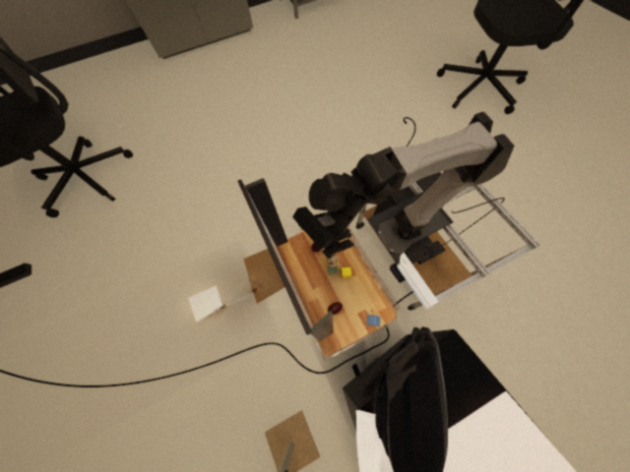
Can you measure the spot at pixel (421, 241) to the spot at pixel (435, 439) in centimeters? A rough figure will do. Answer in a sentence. In the real scene, the spot at pixel (421, 241) and the spot at pixel (435, 439) are separated by 54 cm, point to point.
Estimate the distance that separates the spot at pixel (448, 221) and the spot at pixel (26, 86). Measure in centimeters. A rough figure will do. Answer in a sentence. From the spot at pixel (448, 221) to the spot at pixel (26, 86) it is 195 cm.
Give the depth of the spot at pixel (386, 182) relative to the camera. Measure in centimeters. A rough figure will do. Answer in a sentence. In camera coordinates, the spot at pixel (386, 182) has a depth of 43 cm.
